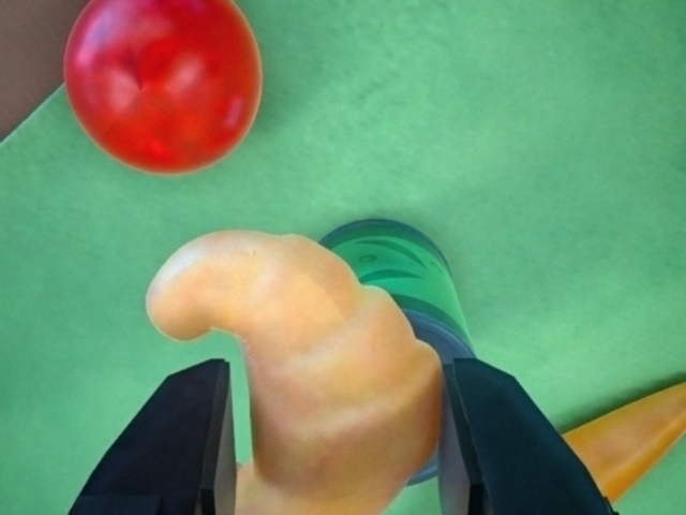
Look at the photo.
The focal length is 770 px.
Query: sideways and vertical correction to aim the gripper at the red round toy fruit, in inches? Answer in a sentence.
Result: Adjust 1.3 in to the left and 1.9 in up.
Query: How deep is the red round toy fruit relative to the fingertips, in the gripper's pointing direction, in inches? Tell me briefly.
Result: The red round toy fruit: 1.8 in.
